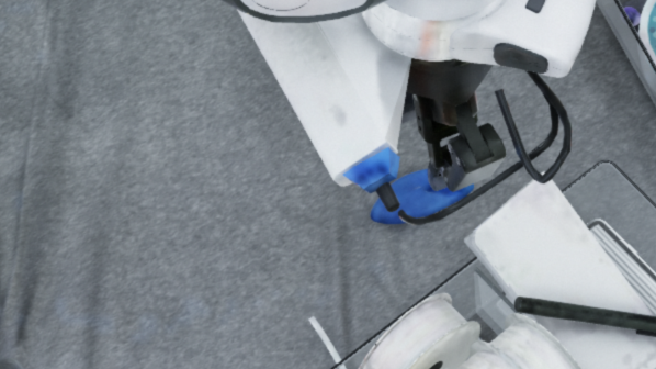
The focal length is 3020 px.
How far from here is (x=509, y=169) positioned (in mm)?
1679

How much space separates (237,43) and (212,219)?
0.128 m

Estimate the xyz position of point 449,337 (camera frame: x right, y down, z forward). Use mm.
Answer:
(71, 90, 1778)

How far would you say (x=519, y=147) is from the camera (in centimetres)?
166.6

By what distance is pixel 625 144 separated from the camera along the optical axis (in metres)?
1.919

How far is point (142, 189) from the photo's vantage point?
1904mm

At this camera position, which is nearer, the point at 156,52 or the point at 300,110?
the point at 300,110

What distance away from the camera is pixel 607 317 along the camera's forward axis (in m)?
1.815

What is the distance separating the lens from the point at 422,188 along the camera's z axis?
1893mm

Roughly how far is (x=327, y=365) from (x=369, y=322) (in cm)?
3.8

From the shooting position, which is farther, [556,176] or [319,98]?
[556,176]

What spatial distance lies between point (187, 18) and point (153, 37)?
0.027 meters

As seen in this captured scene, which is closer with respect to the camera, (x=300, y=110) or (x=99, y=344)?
(x=300, y=110)

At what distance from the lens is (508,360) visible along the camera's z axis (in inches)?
69.30

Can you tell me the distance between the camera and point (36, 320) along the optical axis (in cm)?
186.1

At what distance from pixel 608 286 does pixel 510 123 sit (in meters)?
0.205

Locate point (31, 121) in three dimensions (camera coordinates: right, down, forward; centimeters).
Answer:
(-18.9, -4.0, 192.4)
